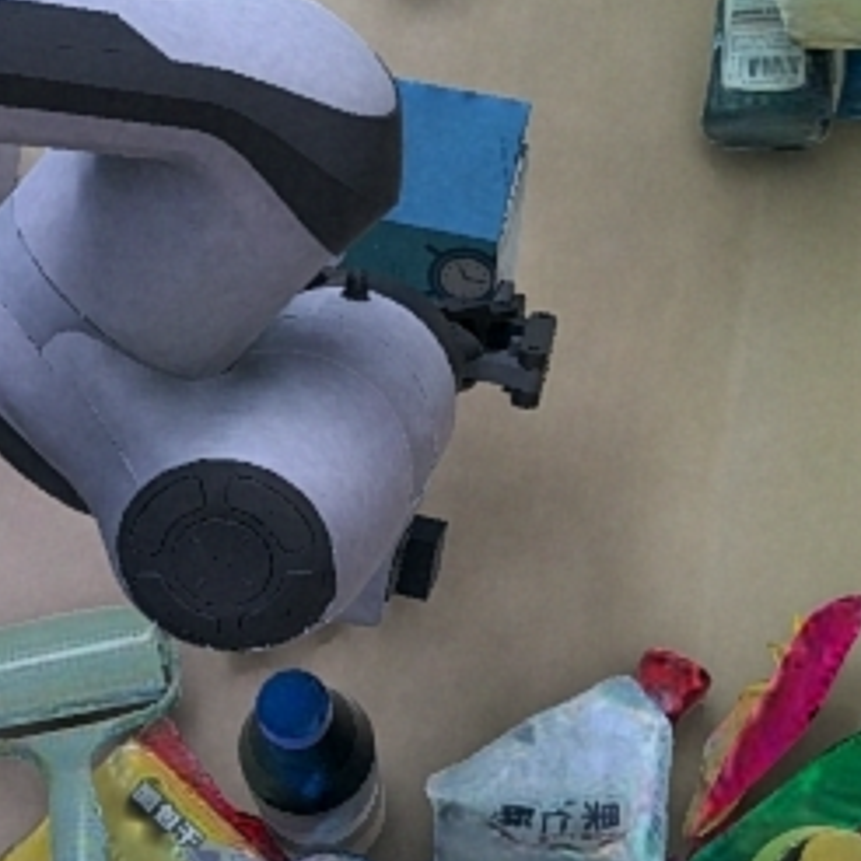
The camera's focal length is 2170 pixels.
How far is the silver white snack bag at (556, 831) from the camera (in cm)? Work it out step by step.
True size ≈ 10.5 cm
Opposite edges: (434, 842), (664, 823)
Size in pixels = √((664 - 434)² + (842 - 823)²) = 231 px
Distance = focal length × true size / size in pixels = 2170 × 10.5 / 231 = 98.6 cm
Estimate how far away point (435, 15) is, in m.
1.265
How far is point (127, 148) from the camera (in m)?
0.641
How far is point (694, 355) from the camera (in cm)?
114.1
